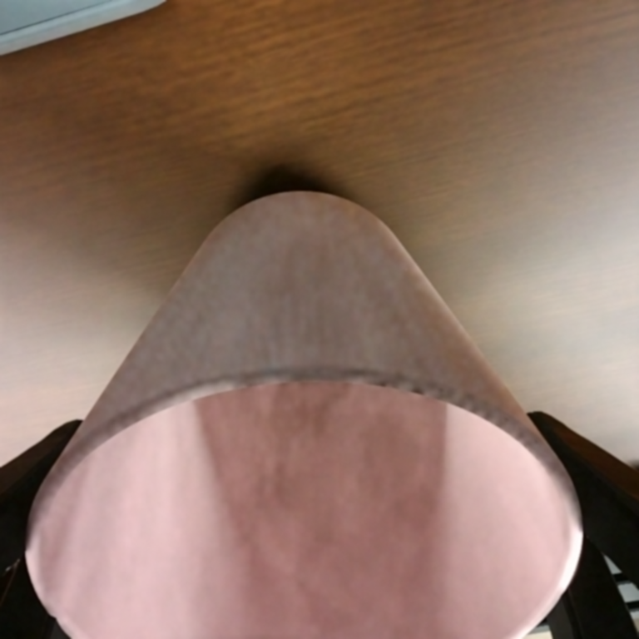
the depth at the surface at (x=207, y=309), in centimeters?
7.6 centimeters
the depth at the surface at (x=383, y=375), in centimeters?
5.8 centimeters
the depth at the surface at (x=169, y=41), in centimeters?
12.5 centimeters
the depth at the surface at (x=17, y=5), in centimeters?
10.3 centimeters
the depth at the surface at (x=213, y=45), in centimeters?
12.5 centimeters
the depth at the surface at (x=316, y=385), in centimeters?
15.6 centimeters
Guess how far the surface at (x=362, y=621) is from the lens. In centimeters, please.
10.6 centimeters
